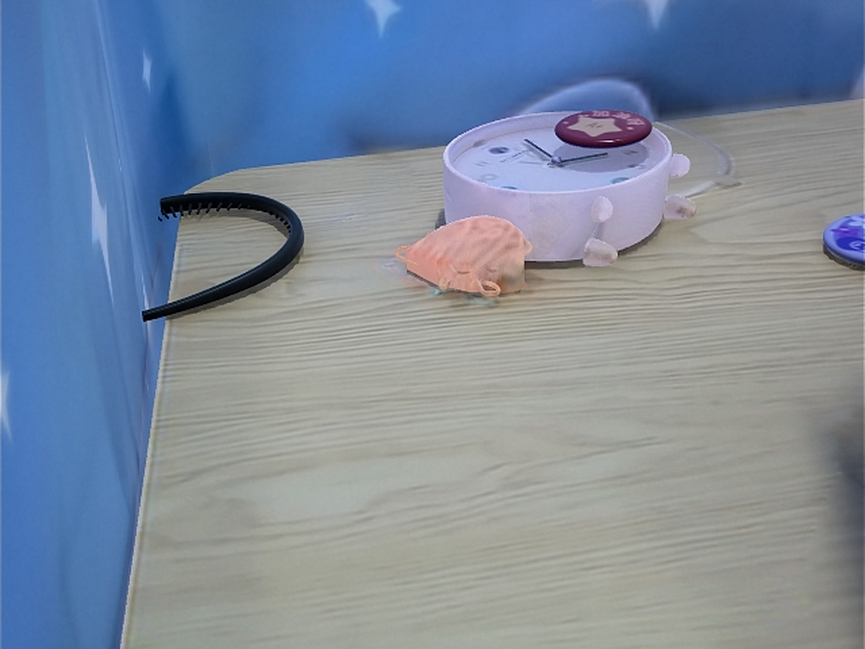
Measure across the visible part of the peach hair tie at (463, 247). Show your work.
Physical size ≈ 3.5 cm
Endpoints: (458, 289), (467, 217)
Size in pixels = sqrt((467 - 458)^2 + (289 - 217)^2) = 73 px
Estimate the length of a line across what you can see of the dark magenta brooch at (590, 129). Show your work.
Physical size ≈ 5.2 cm
Endpoints: (554, 129), (652, 129)
Size in pixels = 652 - 554 = 98 px
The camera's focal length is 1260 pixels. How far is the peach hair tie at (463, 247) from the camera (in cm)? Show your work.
Depth = focal length * physical size / size in pixels = 1260 * 3.5 / 73 = 60.4 cm
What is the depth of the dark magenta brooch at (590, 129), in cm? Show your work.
Depth = focal length * physical size / size in pixels = 1260 * 5.2 / 98 = 66.9 cm
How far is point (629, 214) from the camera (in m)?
0.63
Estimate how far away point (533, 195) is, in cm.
62.0
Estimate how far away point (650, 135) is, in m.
0.69
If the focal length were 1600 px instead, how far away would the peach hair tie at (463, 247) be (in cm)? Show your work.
Depth = focal length * physical size / size in pixels = 1600 * 3.5 / 73 = 76.7 cm
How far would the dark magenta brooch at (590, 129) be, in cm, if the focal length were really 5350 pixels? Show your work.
Depth = focal length * physical size / size in pixels = 5350 * 5.2 / 98 = 283.9 cm
